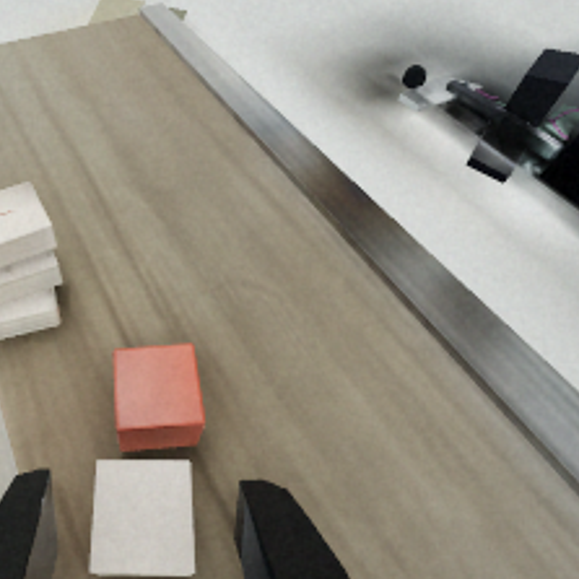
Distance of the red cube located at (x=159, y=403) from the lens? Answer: approximately 14.3 cm
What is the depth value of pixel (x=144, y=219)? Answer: approximately 21.6 cm
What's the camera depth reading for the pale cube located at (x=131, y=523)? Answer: approximately 12.2 cm
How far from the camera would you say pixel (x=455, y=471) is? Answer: approximately 19.3 cm
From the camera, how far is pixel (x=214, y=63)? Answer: approximately 29.6 cm
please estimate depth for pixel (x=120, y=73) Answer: approximately 27.7 cm
